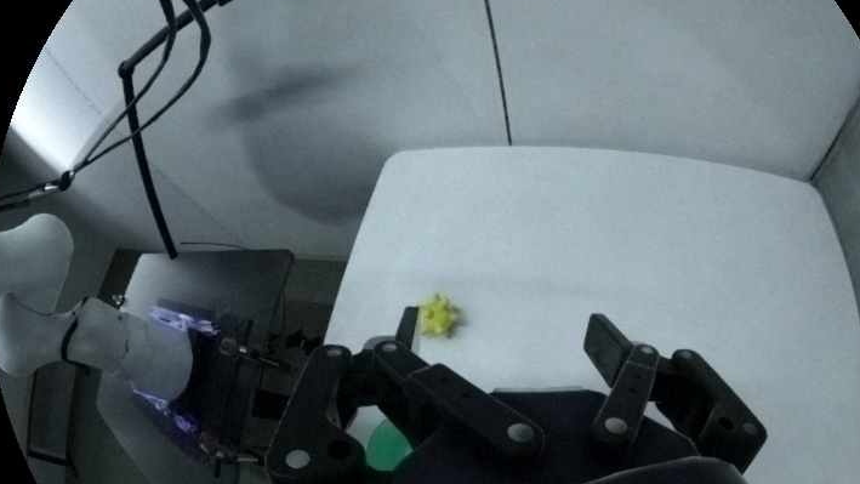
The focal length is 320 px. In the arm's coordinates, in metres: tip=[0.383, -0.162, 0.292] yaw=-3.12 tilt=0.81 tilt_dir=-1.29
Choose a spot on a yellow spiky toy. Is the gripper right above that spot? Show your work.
Yellow spiky toy: at (439, 315)
Where the gripper would land: (519, 388)
Error right in the picture ≈ -0.119 m
Error up in the picture ≈ 0.108 m
Picture right, in the arm's axes = (cos(yaw), sin(yaw)) = (cos(-3.12), sin(-3.12)) = (-1.000, -0.022)
Picture up, in the arm's axes = (-sin(yaw), cos(yaw)) = (0.022, -1.000)
Move = error right × picture right + error up × picture up = -0.119 × (-1.000, -0.022) + 0.108 × (0.022, -1.000) = (0.121, -0.105) m
Target = tip + move = (0.383, -0.162) + (0.121, -0.105) = (0.504, -0.267) m
Length of the move = √(0.121² + (-0.105)²) = 0.160 m
Lined up (within 0.02 m)? 0.160 ≥ 0.02, so no
